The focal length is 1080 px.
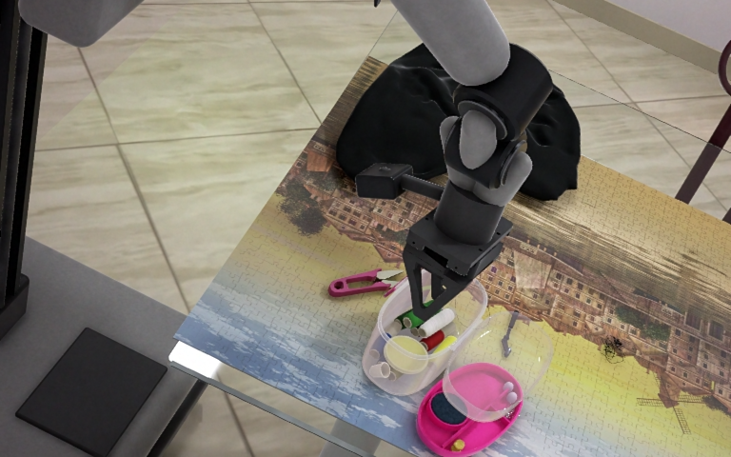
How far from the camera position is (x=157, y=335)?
176.2 cm

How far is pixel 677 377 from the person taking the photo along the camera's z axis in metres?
1.221

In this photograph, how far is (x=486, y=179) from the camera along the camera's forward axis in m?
0.900

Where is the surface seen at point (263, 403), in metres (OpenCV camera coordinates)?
(-0.097, 0.166, 1.030)

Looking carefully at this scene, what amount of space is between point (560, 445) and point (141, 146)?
4.937ft

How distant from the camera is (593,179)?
1.443m

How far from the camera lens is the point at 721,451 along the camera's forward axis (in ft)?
3.803

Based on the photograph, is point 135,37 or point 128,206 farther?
point 135,37

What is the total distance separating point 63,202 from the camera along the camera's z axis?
7.186ft

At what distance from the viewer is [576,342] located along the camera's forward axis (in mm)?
1213

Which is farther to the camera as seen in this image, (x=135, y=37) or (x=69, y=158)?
(x=135, y=37)

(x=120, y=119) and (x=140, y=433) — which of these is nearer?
(x=140, y=433)

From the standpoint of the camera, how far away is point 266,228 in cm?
119.5

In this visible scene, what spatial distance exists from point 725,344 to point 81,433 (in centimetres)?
91.0

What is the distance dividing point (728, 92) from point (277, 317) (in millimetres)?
819

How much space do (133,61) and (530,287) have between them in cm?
158.5

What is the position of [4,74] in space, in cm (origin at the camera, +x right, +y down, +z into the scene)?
(-42.4, -18.0, 127.0)
